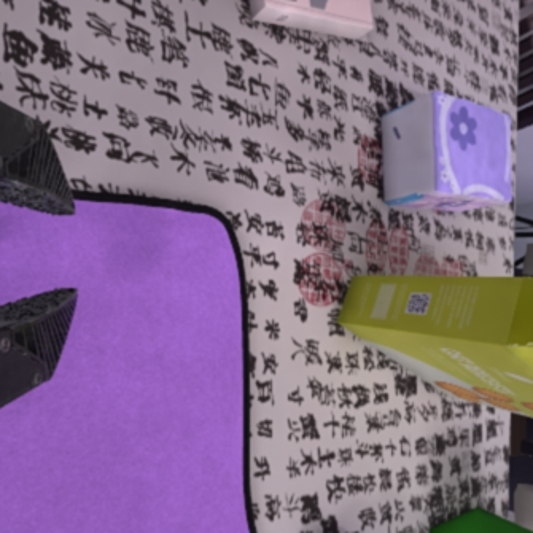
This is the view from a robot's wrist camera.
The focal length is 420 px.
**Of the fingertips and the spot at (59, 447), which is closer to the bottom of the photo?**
The spot at (59, 447)

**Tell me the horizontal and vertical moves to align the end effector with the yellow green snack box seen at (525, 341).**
Right by 25.6 cm, down by 5.5 cm

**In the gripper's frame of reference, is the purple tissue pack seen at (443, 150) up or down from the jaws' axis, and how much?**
Up by 8.9 cm

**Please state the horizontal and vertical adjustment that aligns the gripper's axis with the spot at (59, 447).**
Left by 3.1 cm, down by 12.5 cm

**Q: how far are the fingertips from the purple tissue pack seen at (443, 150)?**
Roughly 34.4 cm

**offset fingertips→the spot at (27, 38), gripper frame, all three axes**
Left by 5.4 cm, up by 13.5 cm, forward by 6.6 cm

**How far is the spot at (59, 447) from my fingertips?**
Roughly 13.8 cm

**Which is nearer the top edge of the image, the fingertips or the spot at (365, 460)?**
The fingertips

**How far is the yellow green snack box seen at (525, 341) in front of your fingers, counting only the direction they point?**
Roughly 8.2 cm

